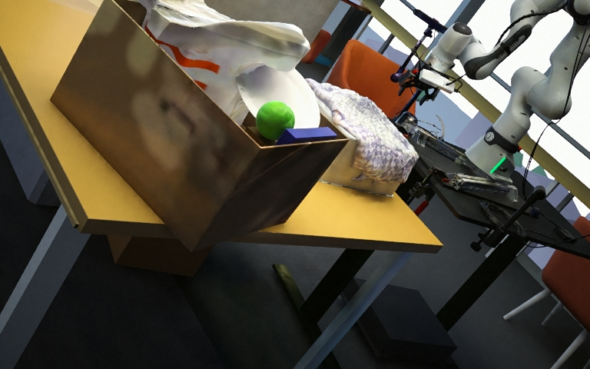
Query: Give me the depth of pixel [384, 207].
a) 6.9 ft
b) 1.6 ft
c) 3.4 ft
Result: a
Query: Next, the distance between pixel [240, 319] and the checked cloth seen at [362, 115].
a) 0.8 ft
b) 5.9 ft
c) 1.5 ft
d) 3.0 ft
Result: d
Query: What's the as-the-crow-flies distance from the brown cardboard box seen at [101, 88] to the green ball seen at [283, 117]?
a) 1.3 ft
b) 8.9 ft
c) 4.6 ft
d) 2.4 ft
Result: a
